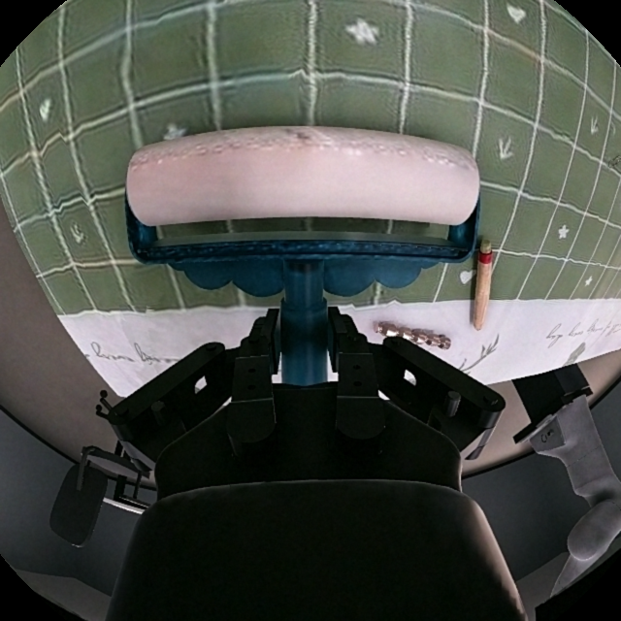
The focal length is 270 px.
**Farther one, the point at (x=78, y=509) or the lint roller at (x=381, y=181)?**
point at (x=78, y=509)

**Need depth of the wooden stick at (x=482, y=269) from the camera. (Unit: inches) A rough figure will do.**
7

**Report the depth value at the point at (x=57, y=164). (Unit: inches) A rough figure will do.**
4

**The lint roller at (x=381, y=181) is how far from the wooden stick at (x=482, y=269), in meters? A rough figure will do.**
0.12

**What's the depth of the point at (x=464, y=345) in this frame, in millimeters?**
243

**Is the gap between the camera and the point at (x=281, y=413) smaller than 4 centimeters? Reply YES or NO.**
NO

